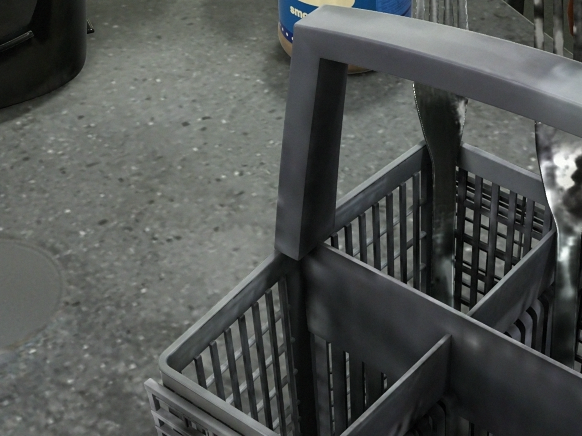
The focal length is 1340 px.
Input: What is the Euclidean distance between the metal fork at [444, 110] and the dark grey cutlery basket at [421, 343]? Tell me briefly.
Output: Looks like 9.1 centimeters.
Input: Along the viewing direction, how far away is the dark grey cutlery basket at [421, 343]? Tell me briefly.
Output: Around 43.1 centimeters.
Input: how much farther is point [255, 88] compared to point [406, 374]
Tell me briefly.
Output: Around 31.7 centimeters deeper.
Input: Point [223, 64] is less than 100 centimeters from camera, true? Write 1 for yes and 0 for no.
Output: 1
Input: Guess how far the metal fork at [444, 110] is from the lens. Answer in a sentence.
Output: I'd say 47.6 centimeters.
